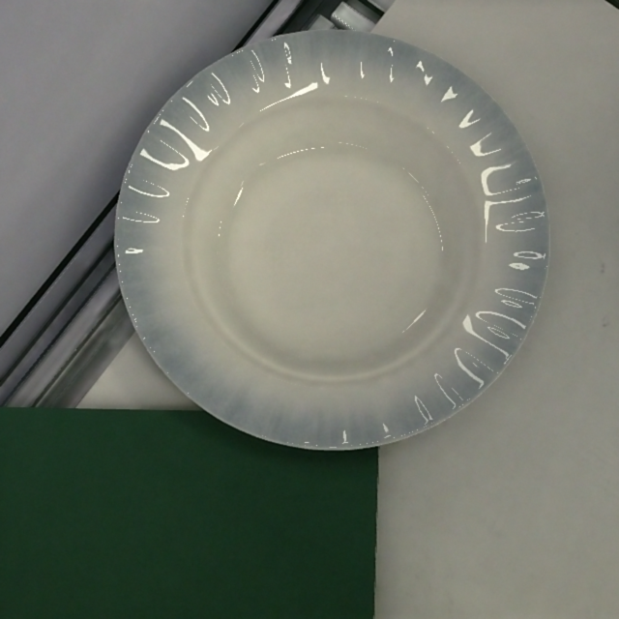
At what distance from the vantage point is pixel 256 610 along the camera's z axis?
0.978 metres

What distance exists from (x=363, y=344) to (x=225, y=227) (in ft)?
0.297

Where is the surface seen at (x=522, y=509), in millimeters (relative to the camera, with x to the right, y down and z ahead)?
(104, 97, 1010)

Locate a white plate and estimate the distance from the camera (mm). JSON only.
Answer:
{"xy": [310, 177], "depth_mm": 1040}

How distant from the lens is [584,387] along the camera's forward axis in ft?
3.360

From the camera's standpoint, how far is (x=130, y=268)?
99.3cm

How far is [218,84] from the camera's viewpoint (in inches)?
40.00

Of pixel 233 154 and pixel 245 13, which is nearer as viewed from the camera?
pixel 233 154

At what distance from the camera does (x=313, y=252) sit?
1032 millimetres

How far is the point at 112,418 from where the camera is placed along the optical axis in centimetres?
100.7

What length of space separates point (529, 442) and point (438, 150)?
0.494ft

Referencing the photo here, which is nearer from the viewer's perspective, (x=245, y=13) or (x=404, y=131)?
(x=404, y=131)

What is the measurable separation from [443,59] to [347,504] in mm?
223

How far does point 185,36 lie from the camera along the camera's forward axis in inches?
41.09

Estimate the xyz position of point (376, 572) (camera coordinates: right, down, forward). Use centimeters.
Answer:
(3.3, 12.7, 100.2)

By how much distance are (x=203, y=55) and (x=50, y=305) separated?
0.508 ft

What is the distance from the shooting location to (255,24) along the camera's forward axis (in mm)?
1151

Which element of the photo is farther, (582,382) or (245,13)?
(245,13)
